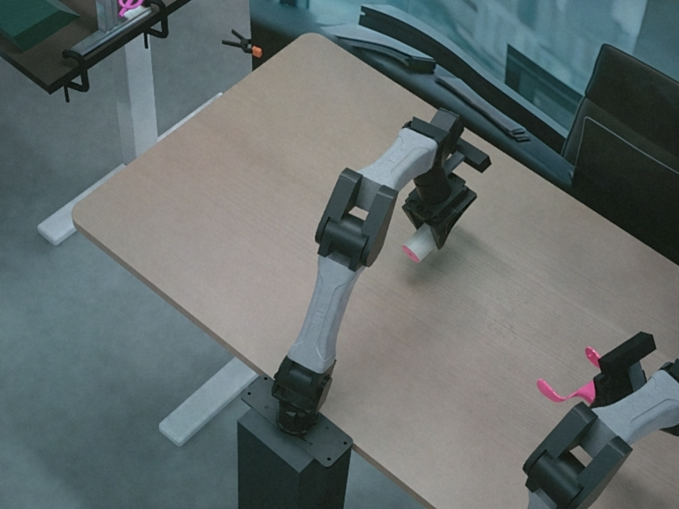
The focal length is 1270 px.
Say the depth of the pink lint roller handle at (549, 394). (Unit: m) Digits only.
Answer: 2.01
i need the depth for the white cylindrical roll at (414, 250)
(Unit: m) Digits only.
Answer: 2.22
Q: distance between the spot at pixel (459, 420) and the white cylindrical roll at (414, 250)? (Unit: m) Digits only.
Answer: 0.31
Depth to the spot at pixel (322, 353), please. (Unit: m) Digits only.
Answer: 1.98
Need depth of the spot at pixel (419, 366) from the camera. (Unit: m) Digits only.
Answer: 2.19
